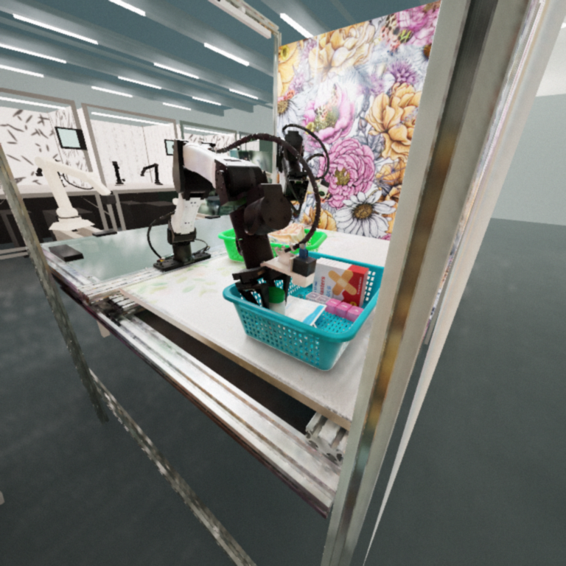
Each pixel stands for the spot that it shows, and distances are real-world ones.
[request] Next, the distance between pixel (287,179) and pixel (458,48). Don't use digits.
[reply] Sixty-seven centimetres
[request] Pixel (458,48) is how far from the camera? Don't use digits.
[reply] Eleven centimetres
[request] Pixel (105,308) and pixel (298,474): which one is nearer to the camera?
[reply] Pixel (298,474)
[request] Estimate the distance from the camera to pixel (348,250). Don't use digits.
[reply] One hundred ten centimetres
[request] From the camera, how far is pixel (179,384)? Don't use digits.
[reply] Forty-seven centimetres
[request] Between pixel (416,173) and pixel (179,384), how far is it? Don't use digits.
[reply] Fifty centimetres
